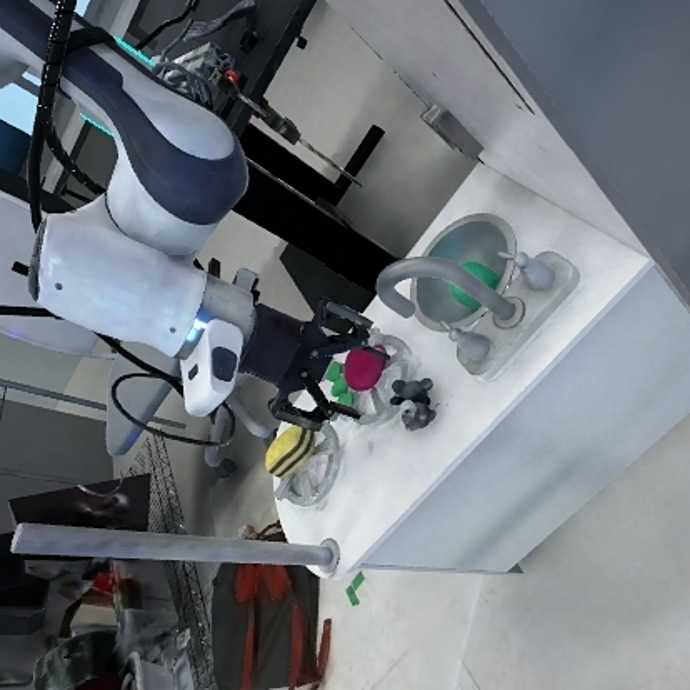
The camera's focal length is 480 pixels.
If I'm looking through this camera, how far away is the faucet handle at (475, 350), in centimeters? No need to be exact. ~52 cm
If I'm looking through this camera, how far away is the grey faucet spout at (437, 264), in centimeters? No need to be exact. ~45 cm
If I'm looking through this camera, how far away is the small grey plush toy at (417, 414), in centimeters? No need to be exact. ~56 cm
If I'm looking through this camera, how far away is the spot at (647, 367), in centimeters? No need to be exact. ~58 cm
